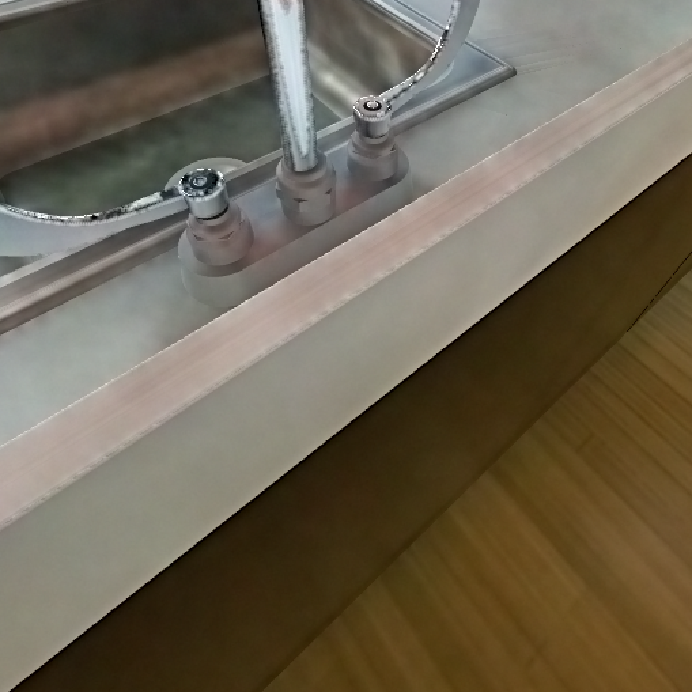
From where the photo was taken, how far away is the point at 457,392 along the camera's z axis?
362 millimetres

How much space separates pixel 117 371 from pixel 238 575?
0.132 m

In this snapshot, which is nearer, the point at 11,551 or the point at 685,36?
the point at 11,551

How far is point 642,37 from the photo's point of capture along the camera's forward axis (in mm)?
388

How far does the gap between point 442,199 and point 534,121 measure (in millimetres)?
230

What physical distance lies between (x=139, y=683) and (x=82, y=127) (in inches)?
18.37

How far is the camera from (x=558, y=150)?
184mm

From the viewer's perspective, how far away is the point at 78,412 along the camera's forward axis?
0.481ft

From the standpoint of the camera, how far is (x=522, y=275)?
0.264 m

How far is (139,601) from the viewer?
9.42 inches

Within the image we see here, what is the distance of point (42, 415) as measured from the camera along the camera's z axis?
0.258m

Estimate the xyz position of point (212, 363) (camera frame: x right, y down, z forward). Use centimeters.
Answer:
(-3.5, 0.1, 15.1)

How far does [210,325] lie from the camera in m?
0.156

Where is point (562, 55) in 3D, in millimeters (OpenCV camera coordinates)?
(195, -260, 378)

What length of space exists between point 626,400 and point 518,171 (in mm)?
1130

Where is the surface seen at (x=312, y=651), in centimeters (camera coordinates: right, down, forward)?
(-4.0, 46.6, 99.6)

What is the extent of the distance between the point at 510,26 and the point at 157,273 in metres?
0.382

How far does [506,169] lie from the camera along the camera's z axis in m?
0.180

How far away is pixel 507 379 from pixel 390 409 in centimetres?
23.1
